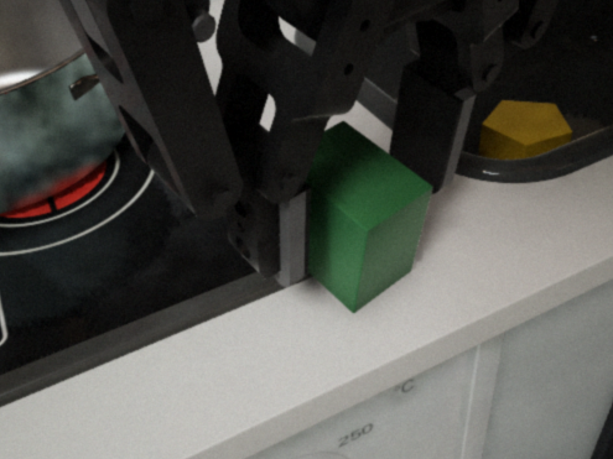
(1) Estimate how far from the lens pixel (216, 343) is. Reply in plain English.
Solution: 198 millimeters.
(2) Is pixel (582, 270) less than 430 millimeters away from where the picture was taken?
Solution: Yep.
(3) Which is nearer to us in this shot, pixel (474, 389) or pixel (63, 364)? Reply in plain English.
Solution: pixel (63, 364)
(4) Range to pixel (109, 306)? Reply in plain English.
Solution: 207 millimeters or so.
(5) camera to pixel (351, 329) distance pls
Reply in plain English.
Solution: Its depth is about 198 millimeters.
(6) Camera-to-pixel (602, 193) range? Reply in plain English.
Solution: 235 millimeters, roughly.
